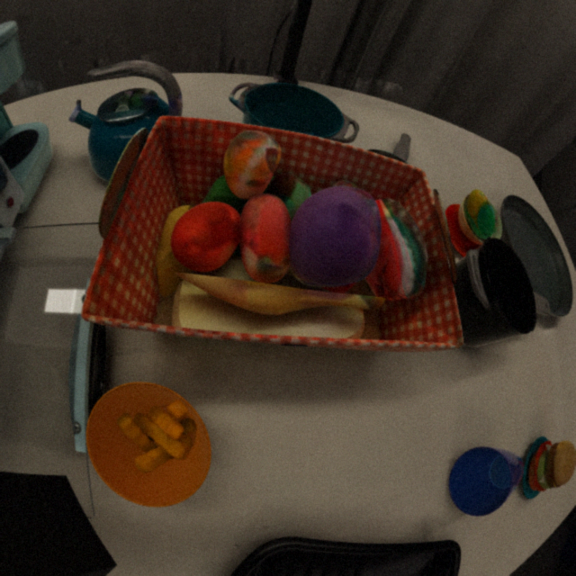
Find the depth of the toy tomato at pixel column 193, row 238. (Unit: centimeters) No need to be exact. Just the number.
=> 19
What's the distance to the purple toy vegetable at pixel column 339, row 223 from the camera position? (Unit: centimeters) No need to be exact. Just the number.
=> 17
camera to the kettle lid at pixel column 135, row 99 distance pls
(Unit: centimeters) No need to be exact. Just the number.
=> 23
Range to the red oval toy at pixel column 257, row 249? (Unit: centimeters) No need to be exact. Just the number.
=> 20
What's farther from the viewpoint: the blue cup at pixel column 489, row 478 or the green yellow toy at pixel column 483, row 212?
=> green yellow toy
distance camera the point at column 328, row 497
(Unit: centimeters) No need to be exact. Just the number.
=> 21
How far is the point at column 81, row 141 from me, looking through this camera? (Unit: centimeters) No need to be exact. Just the number.
=> 29
For the point at column 491, row 306 and the point at column 158, row 514, whose distance to the camera is larger?
=> point at column 491, row 306
